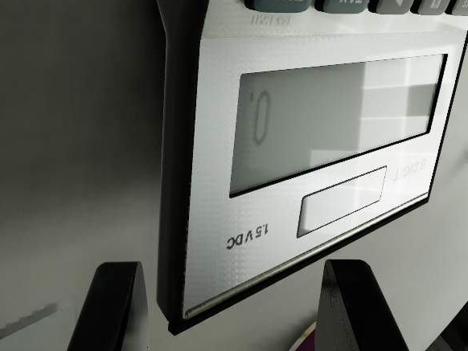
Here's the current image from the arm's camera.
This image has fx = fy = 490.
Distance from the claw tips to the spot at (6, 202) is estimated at 4.3 centimeters.
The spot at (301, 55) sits 4.6 centimeters from the gripper's fingertips.
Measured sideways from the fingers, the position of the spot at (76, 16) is 2.4 centimeters left.
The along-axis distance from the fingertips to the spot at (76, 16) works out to 1.3 centimeters.
